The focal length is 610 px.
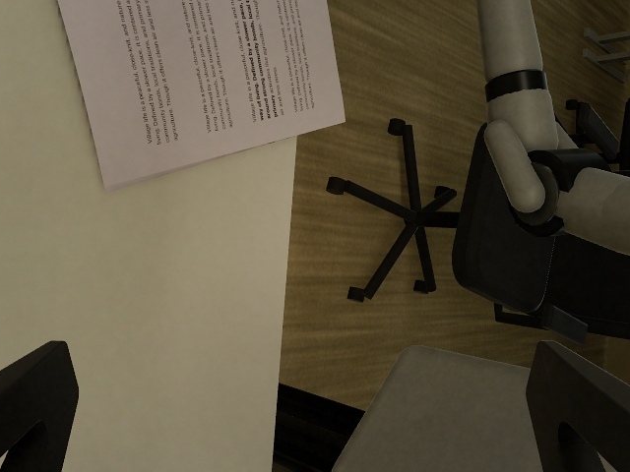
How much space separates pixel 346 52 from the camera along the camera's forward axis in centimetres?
194.1

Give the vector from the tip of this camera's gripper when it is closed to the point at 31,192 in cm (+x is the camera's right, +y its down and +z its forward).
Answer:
(-20.6, -5.7, 32.9)

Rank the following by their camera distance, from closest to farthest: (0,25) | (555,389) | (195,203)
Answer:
(555,389), (0,25), (195,203)

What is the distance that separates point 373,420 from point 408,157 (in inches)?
61.44

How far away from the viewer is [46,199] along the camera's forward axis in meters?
0.455

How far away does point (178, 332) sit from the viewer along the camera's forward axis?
1.783 feet

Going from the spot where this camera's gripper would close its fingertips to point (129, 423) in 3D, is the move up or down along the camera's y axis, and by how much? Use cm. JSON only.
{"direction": "down", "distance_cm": 13.3}

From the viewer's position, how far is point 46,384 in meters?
0.104

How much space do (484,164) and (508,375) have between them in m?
1.177

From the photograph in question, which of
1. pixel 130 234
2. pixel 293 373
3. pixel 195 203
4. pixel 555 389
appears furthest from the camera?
pixel 293 373

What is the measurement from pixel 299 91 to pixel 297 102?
0.038 ft

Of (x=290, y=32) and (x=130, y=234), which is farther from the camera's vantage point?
(x=290, y=32)

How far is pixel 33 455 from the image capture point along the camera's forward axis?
0.336 feet

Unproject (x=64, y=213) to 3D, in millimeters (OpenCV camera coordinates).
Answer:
(-192, -17, 465)

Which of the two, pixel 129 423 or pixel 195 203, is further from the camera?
pixel 195 203

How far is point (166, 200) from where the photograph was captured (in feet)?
1.733

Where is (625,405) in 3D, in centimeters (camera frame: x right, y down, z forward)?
(4.3, 2.4, 8.6)

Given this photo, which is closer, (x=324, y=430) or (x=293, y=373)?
(x=324, y=430)

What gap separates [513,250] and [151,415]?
138.7 cm

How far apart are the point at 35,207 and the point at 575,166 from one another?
0.480 meters

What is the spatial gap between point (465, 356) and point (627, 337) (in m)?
1.389

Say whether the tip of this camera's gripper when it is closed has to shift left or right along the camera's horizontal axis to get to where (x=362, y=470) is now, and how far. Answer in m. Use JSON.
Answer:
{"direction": "right", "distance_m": 0.044}

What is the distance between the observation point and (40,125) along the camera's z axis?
0.449m

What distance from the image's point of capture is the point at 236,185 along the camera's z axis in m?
0.582

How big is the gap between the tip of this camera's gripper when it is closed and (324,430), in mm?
652

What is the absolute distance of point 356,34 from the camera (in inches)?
77.57

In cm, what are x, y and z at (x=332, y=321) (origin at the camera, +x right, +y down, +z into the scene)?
(5.5, 27.1, 195.2)
